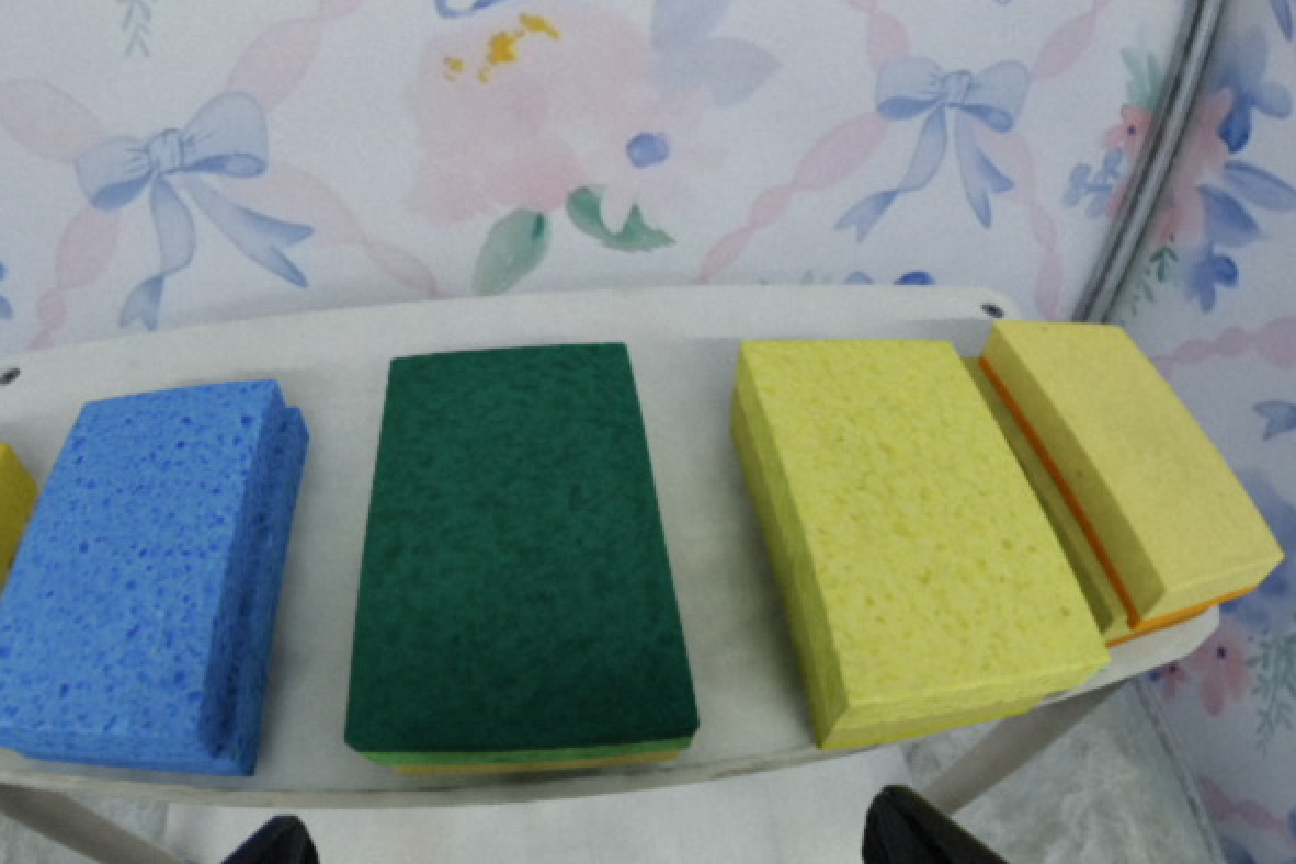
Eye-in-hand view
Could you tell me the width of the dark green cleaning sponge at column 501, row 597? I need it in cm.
6.8 centimetres.
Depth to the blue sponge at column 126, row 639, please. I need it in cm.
14.9 centimetres.
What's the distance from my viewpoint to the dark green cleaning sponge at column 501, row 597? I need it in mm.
151 millimetres.
